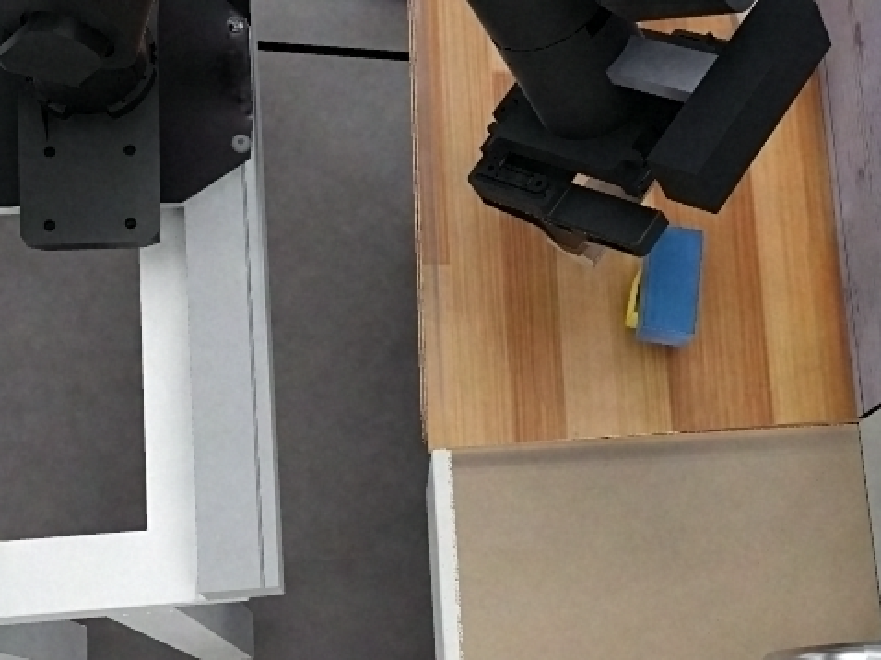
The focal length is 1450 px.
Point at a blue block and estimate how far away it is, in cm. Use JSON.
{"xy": [681, 253], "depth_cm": 77.0}
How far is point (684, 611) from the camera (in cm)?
78.4
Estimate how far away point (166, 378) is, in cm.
79.5
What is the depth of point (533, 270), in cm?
81.5
